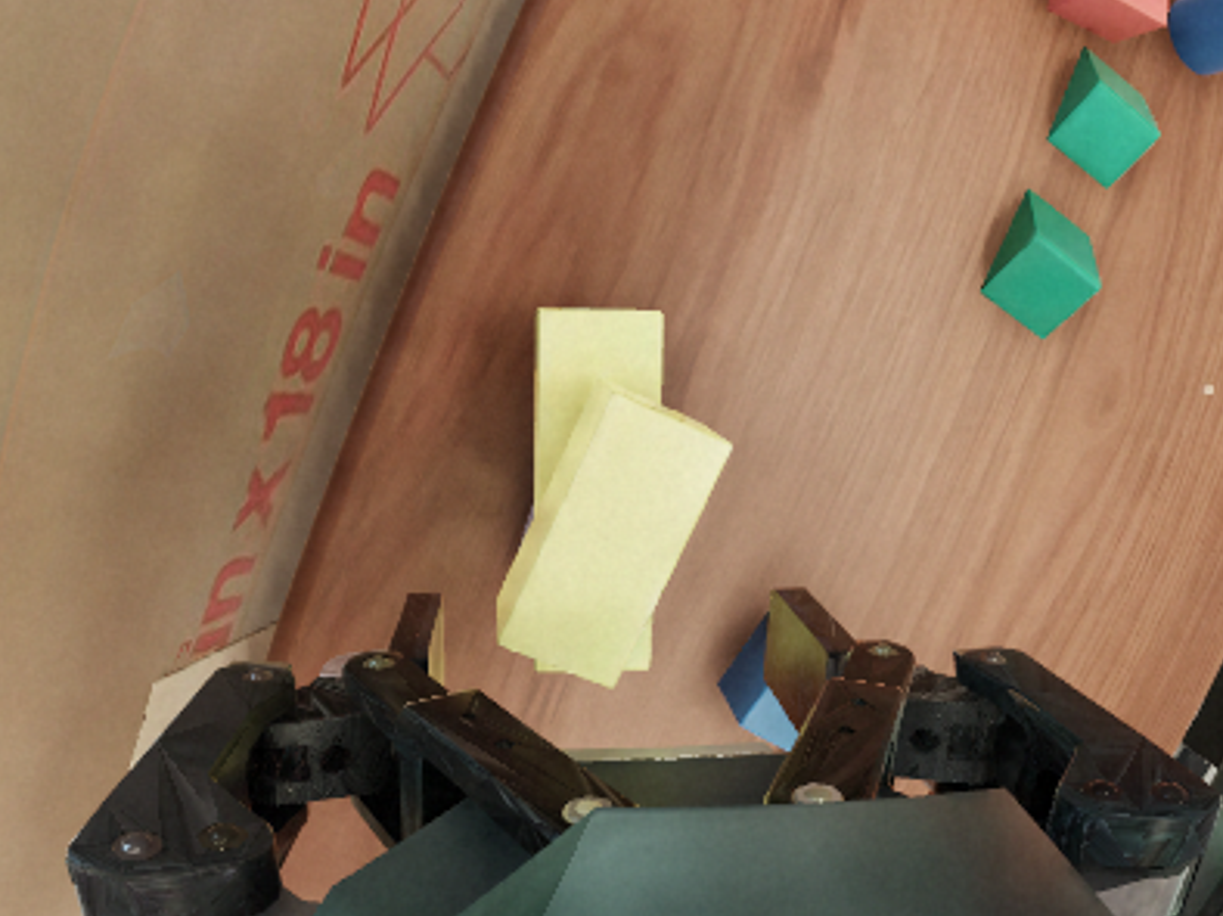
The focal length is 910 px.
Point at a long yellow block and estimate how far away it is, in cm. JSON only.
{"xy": [560, 352], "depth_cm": 21.1}
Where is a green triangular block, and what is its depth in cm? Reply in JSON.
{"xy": [1053, 246], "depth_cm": 23.0}
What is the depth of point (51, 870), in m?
0.224
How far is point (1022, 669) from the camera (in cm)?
12.8
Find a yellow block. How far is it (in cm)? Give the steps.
Location: (622, 510)
Edge pixels: (549, 664), (667, 407)
Apparent size = √((667 - 549)² + (664 - 407)²) = 283 px
Physical size ≈ 6.1 cm
Depth = focal length × physical size / apparent size = 910 × 6.1 / 283 = 19.6 cm
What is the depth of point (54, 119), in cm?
12.5
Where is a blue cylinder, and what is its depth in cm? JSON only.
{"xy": [1218, 35], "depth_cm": 21.3}
